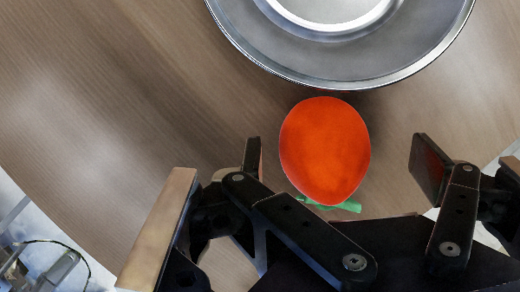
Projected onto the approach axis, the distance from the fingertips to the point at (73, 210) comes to 1.7 cm.
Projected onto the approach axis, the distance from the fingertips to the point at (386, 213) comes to 1.9 cm.
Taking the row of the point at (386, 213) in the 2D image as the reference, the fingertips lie above it.
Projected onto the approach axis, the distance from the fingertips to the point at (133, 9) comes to 1.9 cm.
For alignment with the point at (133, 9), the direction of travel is left.
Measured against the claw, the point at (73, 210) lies left.
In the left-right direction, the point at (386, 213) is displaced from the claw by 4.3 cm to the right.
